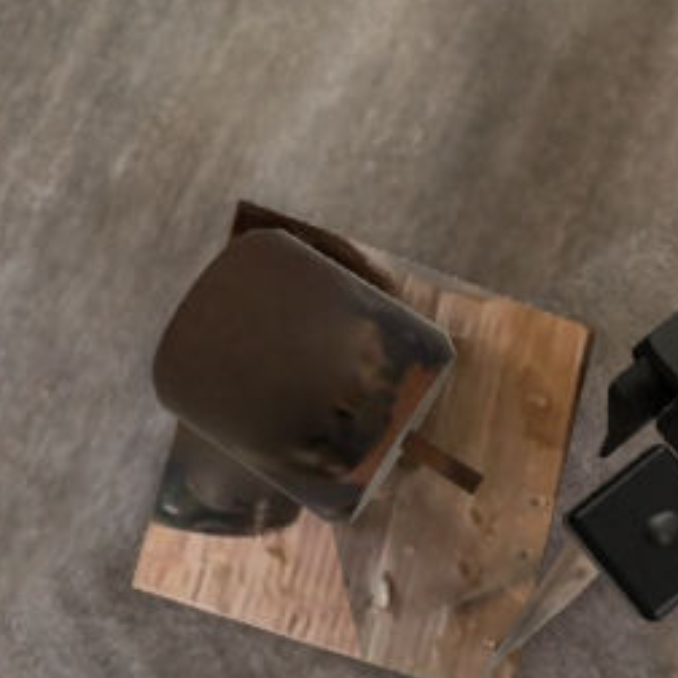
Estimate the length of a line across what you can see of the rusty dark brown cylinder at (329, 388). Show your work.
Actual size ≈ 15.0 cm
Edge pixels: (186, 293), (475, 486)
Apparent size = √((475 - 186)² + (486 - 293)²) = 348 px
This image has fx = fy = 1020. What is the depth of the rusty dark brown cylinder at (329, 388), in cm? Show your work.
Depth = focal length · actual size / apparent size = 1020 · 15.0 / 348 = 44.0 cm
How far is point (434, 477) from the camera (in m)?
0.497
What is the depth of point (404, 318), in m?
0.440
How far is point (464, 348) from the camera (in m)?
0.515
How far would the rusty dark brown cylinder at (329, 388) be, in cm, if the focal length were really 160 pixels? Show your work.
Depth = focal length · actual size / apparent size = 160 · 15.0 / 348 = 6.9 cm
